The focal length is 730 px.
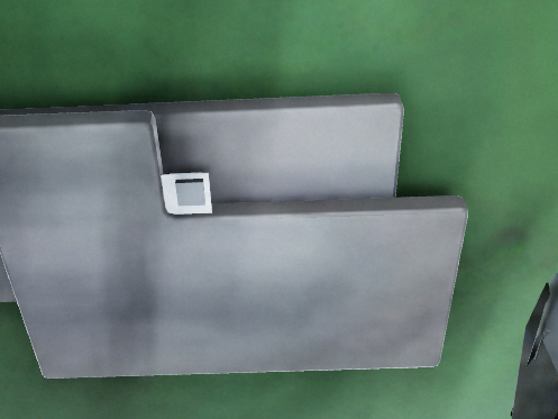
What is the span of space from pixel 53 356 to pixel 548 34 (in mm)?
109

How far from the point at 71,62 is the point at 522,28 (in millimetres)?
72

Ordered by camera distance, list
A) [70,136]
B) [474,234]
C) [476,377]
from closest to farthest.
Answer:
[70,136] < [474,234] < [476,377]

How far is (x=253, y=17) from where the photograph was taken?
0.115 meters

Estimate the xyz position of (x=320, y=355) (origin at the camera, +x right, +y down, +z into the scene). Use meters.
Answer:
(0.008, 0.030, 0.148)

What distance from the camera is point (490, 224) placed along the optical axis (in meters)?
0.143

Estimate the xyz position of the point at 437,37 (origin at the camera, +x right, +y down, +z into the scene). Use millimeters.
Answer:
(25, -27, 118)

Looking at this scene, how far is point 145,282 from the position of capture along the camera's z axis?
0.134 metres

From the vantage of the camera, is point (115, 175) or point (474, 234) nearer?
point (115, 175)

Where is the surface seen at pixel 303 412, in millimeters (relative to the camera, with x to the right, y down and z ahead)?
(6, 50, 178)

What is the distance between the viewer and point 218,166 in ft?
0.414

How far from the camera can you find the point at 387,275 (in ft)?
0.442

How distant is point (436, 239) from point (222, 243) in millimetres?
38

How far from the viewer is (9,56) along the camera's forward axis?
11.8 cm

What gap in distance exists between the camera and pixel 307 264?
132mm

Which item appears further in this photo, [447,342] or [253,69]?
[447,342]

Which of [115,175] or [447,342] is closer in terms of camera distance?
[115,175]

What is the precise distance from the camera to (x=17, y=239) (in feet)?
0.415

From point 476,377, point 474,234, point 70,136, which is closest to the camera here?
point 70,136

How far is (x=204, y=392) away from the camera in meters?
0.172

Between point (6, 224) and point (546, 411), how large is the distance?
0.296 ft

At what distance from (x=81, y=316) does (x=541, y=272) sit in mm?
93
